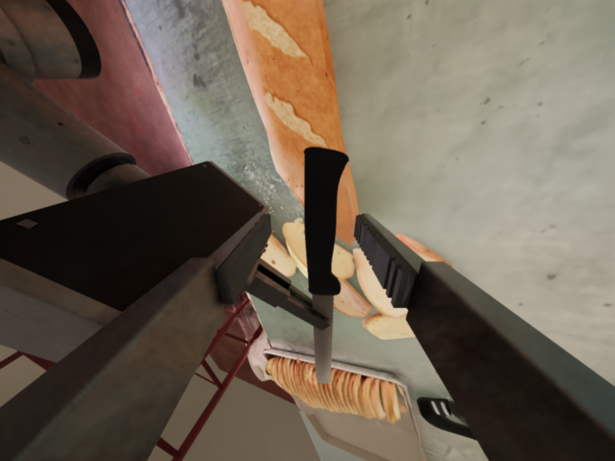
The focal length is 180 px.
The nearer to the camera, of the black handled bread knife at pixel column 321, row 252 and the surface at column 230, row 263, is the surface at column 230, row 263.
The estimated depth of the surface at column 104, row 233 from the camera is eight centimetres.
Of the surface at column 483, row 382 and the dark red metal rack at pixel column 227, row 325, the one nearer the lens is the surface at column 483, row 382.
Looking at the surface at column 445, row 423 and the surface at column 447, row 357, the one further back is the surface at column 445, row 423.
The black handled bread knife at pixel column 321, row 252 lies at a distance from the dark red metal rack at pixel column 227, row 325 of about one hundred eighty-two centimetres.
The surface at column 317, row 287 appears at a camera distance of fifteen centimetres.
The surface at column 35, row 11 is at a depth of twelve centimetres.
